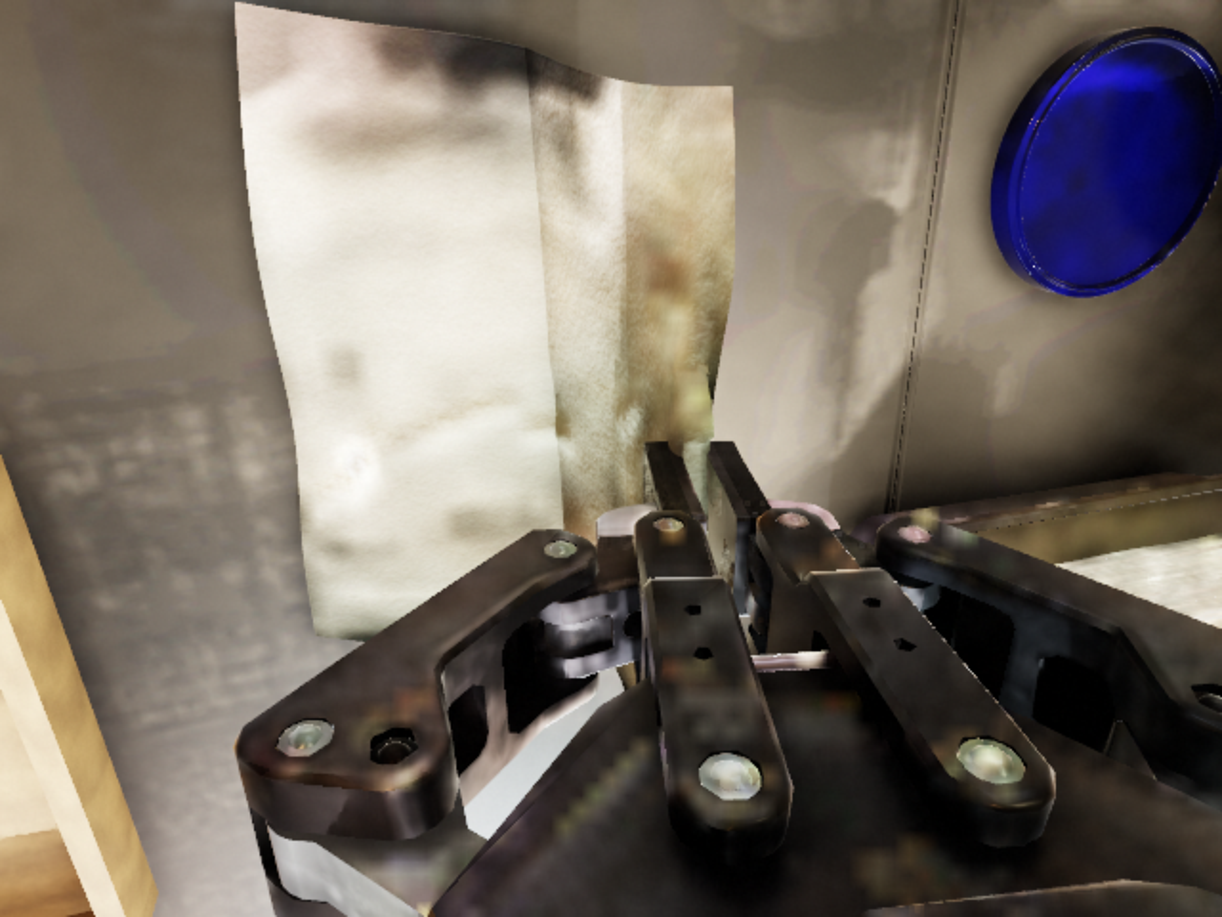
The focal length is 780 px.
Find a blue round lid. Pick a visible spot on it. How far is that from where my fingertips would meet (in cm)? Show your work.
Where the fingertips would meet: pixel (686, 481), depth ≈ 17.4 cm
Blue round lid: pixel (1131, 190), depth ≈ 27.4 cm
Forward = object depth − fingertip depth = 27.4 − 17.4 = 10.0 cm
Right of the fingertips ≈ 16.6 cm
Down from the fingertips ≈ -10.0 cm
Distance = √(forward² + right² + down²) = √(10.0² + 16.6² + (-10.0)²) = 21.8 cm
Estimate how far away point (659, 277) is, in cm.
17.8
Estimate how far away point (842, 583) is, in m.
0.104
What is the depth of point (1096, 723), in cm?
11.3
